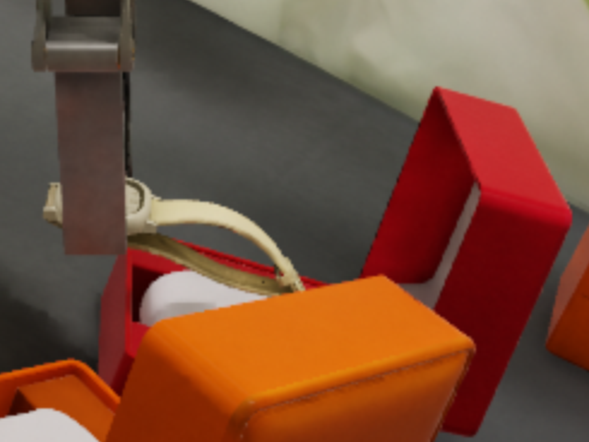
Prompt: Work out how far the cream wristwatch at (x=138, y=219) is from the camera's viewpoint. (Unit: mm)
Response: 542

Prompt: farther from camera: the spot at pixel (x=393, y=255) or the spot at pixel (x=82, y=438)?
Response: spot at pixel (x=393, y=255)

Prompt: How far into the scene is the spot at pixel (x=316, y=373), counting from the camera in mm?
Response: 370

Prompt: Next, the distance between the cream wristwatch at (x=138, y=219) and the spot at pixel (x=323, y=431). (Unit: mm)
Response: 188

Prompt: what is distance of the spot at pixel (x=147, y=282) to the camera
(Unit: mm)
Response: 612

Prompt: which one is more distant the spot at pixel (x=162, y=409) or the spot at pixel (x=30, y=190)
Response: spot at pixel (x=30, y=190)

Prompt: At what distance from the camera does the spot at pixel (x=323, y=431) appear in mm?
Response: 373

